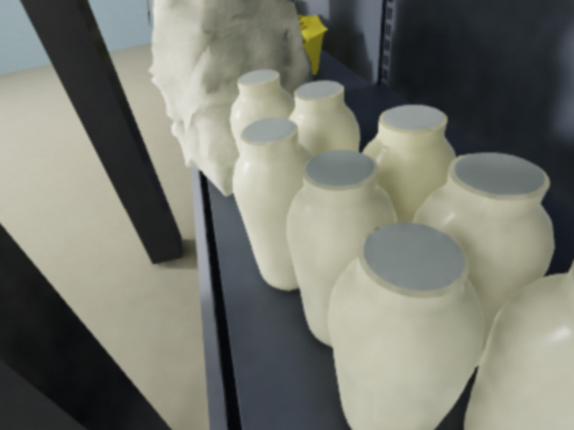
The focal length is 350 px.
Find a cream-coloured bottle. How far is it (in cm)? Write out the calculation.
Pixel: (396, 346)
Endpoints: (333, 350), (484, 323)
Size in pixels = sqrt((484 - 333)^2 + (350 - 323)^2) = 153 px
True size ≈ 6.3 cm
Depth = focal length * true size / size in pixels = 350 * 6.3 / 153 = 14.4 cm
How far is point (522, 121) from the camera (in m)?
0.376
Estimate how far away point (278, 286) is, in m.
0.311
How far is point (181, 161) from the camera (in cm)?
190.0
